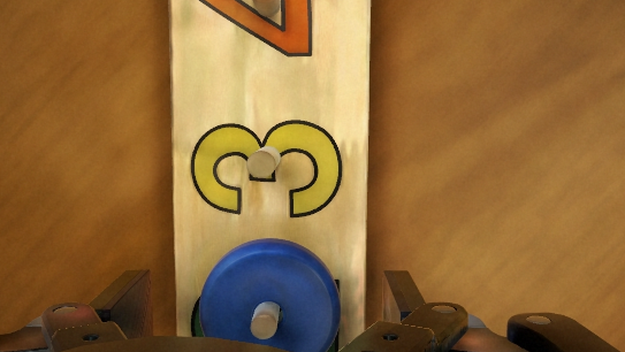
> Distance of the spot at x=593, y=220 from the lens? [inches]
approximately 7.9 in
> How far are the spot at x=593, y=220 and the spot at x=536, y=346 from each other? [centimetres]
approximately 8.6 cm
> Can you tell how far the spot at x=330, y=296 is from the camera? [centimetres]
approximately 18.0 cm
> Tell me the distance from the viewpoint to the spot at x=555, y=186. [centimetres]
approximately 19.9 cm
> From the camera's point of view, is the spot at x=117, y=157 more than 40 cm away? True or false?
false
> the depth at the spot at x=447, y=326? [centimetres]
approximately 13.0 cm
